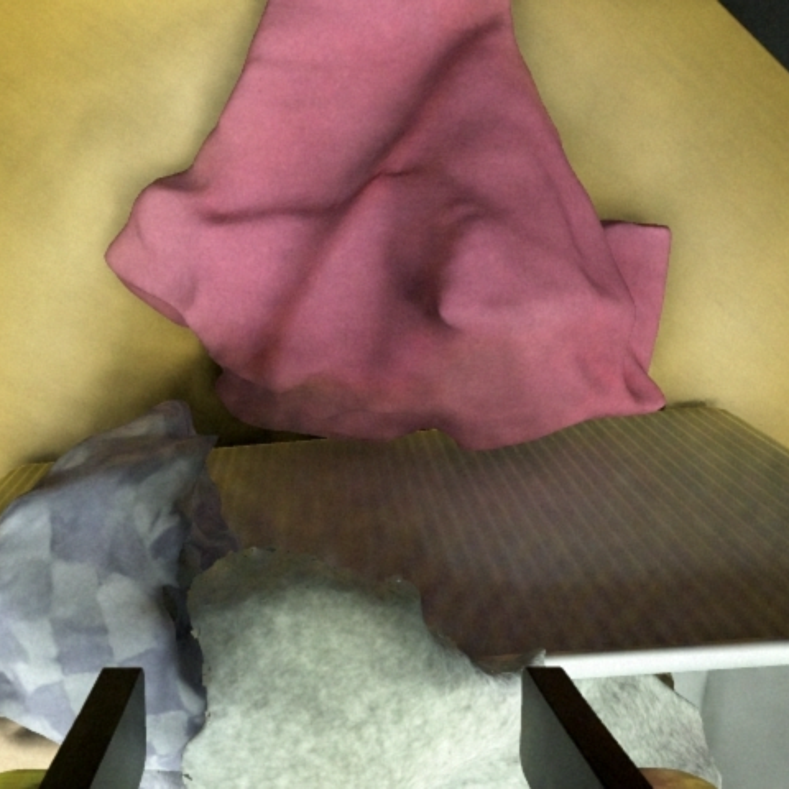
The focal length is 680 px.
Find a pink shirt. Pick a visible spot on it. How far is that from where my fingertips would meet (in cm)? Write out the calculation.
Where the fingertips would meet: pixel (331, 672), depth ≈ 13.7 cm
Pink shirt: pixel (434, 235), depth ≈ 21.1 cm
Ahead = object depth − fingertip depth = 21.1 − 13.7 = 7.4 cm
Right of the fingertips ≈ 3.5 cm
Down from the fingertips ≈ -10.6 cm
Distance = √(ahead² + right² + down²) = √(7.4² + 3.5² + (-10.6)²) = 13.4 cm
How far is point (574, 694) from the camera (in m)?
0.116
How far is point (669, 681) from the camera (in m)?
0.321
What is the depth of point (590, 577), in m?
0.205
